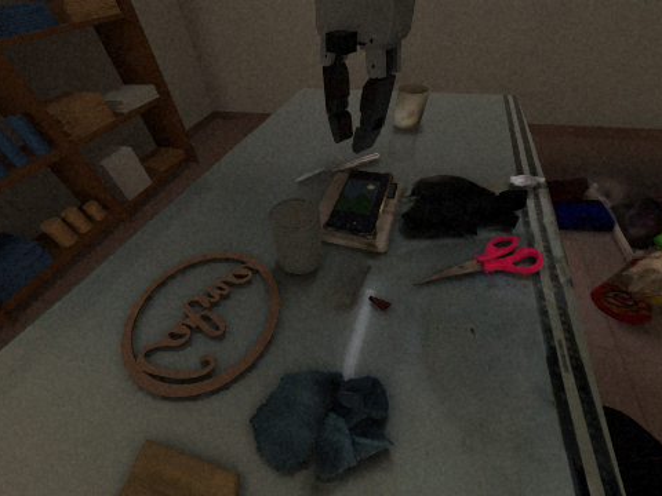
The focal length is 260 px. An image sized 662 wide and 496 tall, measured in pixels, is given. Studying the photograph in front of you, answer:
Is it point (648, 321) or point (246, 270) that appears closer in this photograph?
point (246, 270)

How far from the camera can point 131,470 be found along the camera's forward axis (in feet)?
0.678

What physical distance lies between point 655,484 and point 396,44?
2.330 ft

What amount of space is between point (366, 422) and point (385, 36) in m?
0.430

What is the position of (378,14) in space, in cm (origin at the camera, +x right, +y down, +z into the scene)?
(5.3, -28.4, 32.6)

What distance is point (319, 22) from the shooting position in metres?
0.400

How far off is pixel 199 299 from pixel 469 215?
1.314 ft

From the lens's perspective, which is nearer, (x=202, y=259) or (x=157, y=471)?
(x=157, y=471)

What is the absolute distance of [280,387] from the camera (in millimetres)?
249

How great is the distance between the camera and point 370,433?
9.23 inches

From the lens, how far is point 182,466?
0.207 metres

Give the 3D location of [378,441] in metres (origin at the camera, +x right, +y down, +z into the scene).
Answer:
(0.036, 0.160, 0.221)

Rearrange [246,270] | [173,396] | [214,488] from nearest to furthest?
1. [214,488]
2. [173,396]
3. [246,270]

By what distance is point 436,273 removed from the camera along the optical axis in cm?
35.8

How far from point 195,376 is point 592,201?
2101 millimetres

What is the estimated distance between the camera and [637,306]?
112.6cm

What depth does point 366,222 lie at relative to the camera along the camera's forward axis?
399 millimetres
